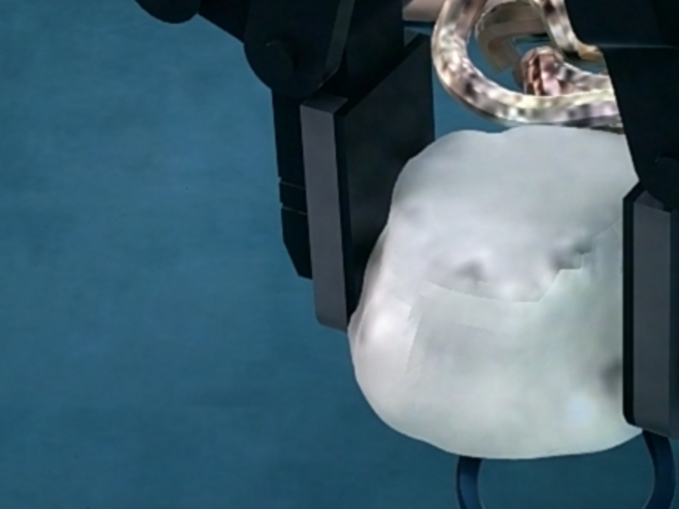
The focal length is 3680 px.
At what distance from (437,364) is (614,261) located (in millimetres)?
27

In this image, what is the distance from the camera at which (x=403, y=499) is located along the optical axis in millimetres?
552

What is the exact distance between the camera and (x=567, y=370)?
466 millimetres

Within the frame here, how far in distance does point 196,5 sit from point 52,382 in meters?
0.124

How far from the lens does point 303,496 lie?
0.554 meters

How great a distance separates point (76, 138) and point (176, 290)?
5.0cm

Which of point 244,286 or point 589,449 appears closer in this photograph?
point 589,449

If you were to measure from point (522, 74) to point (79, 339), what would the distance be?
0.280 feet

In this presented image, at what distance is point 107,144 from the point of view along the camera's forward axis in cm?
63.5

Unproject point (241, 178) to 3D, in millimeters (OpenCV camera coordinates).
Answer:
(-17, -13, 625)

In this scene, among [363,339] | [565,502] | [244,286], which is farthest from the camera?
[244,286]

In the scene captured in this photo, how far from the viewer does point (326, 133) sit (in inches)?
18.60

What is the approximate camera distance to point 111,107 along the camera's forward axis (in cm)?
64.5

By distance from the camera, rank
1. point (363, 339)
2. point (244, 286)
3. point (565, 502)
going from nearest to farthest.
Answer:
point (363, 339) < point (565, 502) < point (244, 286)

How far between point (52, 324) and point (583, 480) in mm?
94

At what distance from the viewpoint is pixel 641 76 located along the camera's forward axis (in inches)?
17.25

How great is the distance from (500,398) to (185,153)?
0.180 m

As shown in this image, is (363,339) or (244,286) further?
(244,286)

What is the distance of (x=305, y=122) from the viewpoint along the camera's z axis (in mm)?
473

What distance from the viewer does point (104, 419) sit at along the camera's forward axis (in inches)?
22.51

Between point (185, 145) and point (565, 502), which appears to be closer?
point (565, 502)

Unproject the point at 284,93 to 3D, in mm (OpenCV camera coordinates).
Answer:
(-7, -21, 471)

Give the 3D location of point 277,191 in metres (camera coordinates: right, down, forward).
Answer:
(-0.010, -0.011, 0.621)
